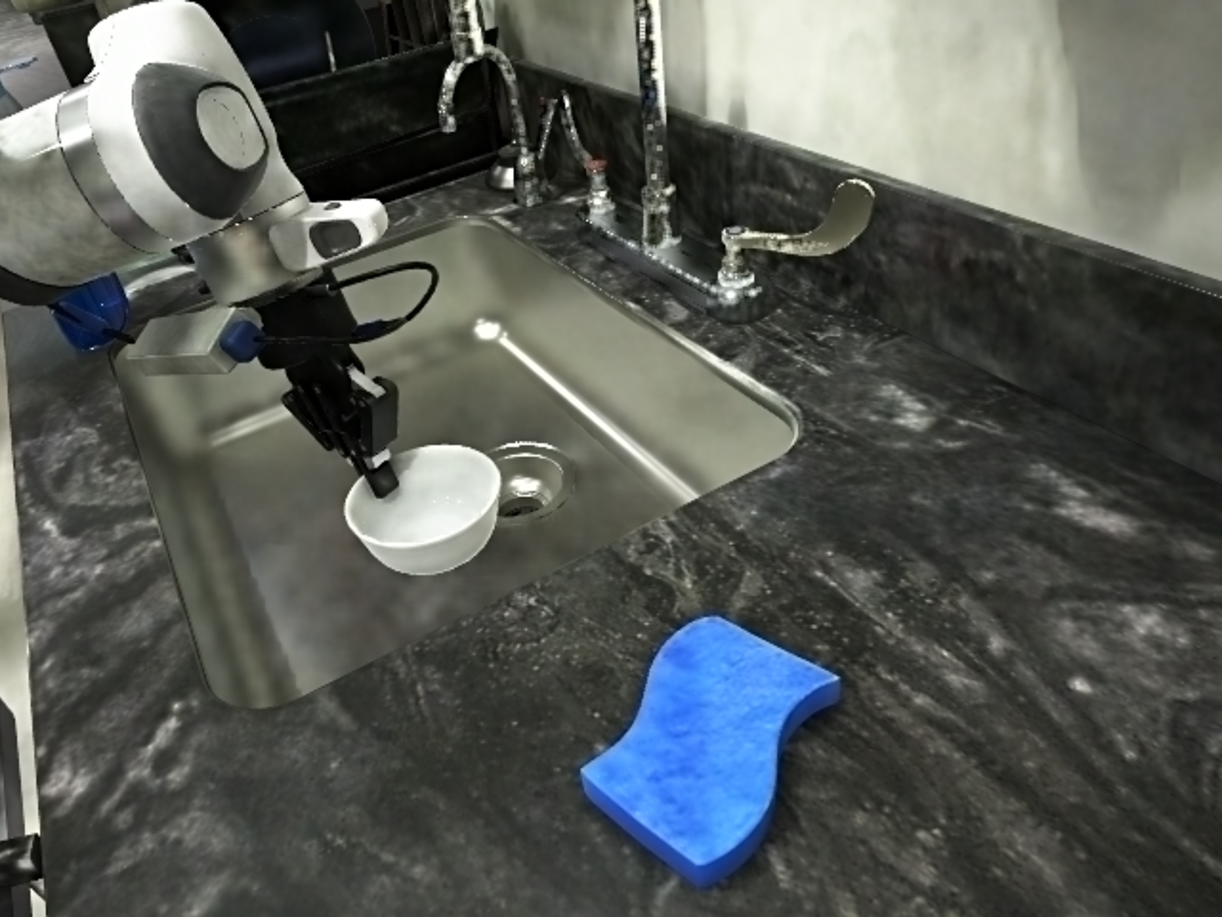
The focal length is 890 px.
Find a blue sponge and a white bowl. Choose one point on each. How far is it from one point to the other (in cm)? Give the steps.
Blue sponge: at (709, 772), depth ≈ 36.4 cm
White bowl: at (421, 514), depth ≈ 71.1 cm
Difference across the image ≈ 18.7 cm
Depth difference = 71.1 − 36.4 = 34.7 cm
Straight-line distance = √(difference across the image² + depth difference²) = √(18.7² + 34.7²) = 39.4 cm
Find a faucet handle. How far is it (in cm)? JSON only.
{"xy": [850, 201], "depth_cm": 59.4}
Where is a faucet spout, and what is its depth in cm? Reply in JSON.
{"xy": [646, 52], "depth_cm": 66.3}
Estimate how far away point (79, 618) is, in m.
0.526
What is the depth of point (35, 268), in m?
0.500
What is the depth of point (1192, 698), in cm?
38.1
